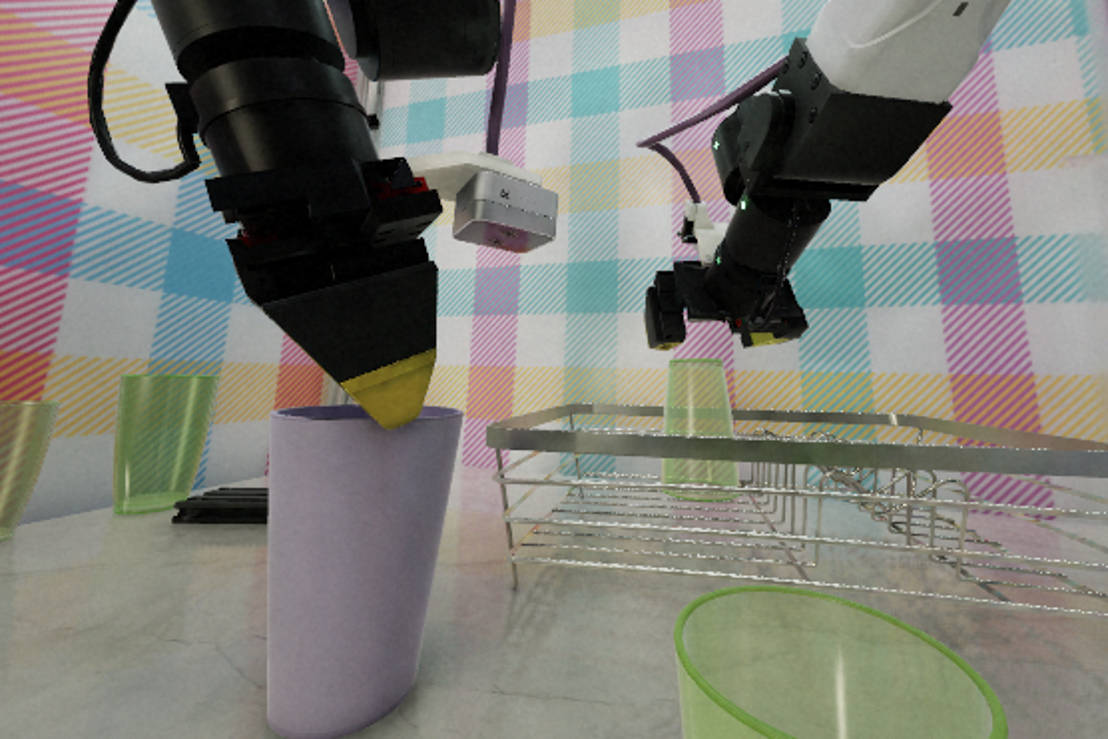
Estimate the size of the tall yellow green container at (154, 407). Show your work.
True size ≈ 14.2 cm
Edges: (158, 511), (169, 374)
Apparent size = √((169 − 158)² + (511 − 374)²) = 137 px
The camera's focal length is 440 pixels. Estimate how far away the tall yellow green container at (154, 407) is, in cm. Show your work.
Distance from the camera = focal length × true size ÷ apparent size = 440 × 14.2 ÷ 137 = 45.6 cm
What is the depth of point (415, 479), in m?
0.198
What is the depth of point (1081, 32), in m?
0.582
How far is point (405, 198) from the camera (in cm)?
15.9
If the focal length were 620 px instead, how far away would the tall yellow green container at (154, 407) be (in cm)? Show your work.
Distance from the camera = focal length × true size ÷ apparent size = 620 × 14.2 ÷ 137 = 64.3 cm
